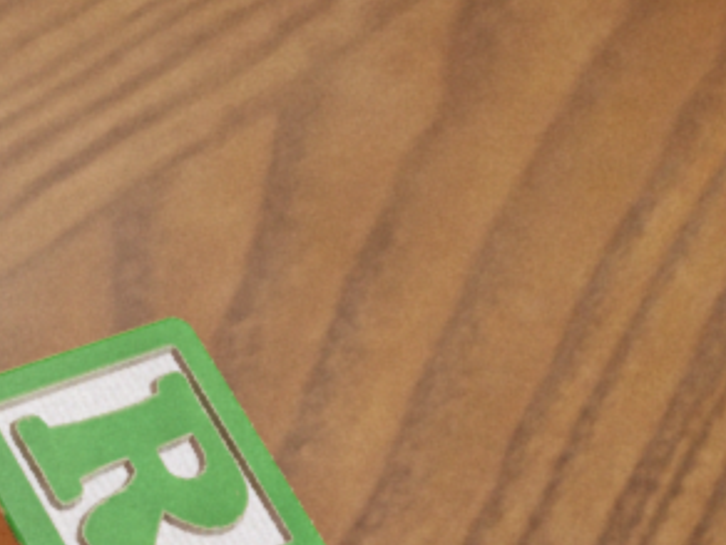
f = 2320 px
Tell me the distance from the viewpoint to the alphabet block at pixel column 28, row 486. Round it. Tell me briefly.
Depth: 8 inches.
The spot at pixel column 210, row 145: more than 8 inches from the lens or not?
Yes
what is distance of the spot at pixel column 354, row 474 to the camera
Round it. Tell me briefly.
About 11 inches from the camera.
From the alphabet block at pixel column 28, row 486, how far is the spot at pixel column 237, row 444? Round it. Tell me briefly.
About 1 inch apart.
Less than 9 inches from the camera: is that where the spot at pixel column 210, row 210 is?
No
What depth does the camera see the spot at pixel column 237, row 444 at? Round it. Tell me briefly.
About 9 inches.
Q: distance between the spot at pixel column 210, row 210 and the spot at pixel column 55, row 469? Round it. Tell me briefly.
3 inches or so.
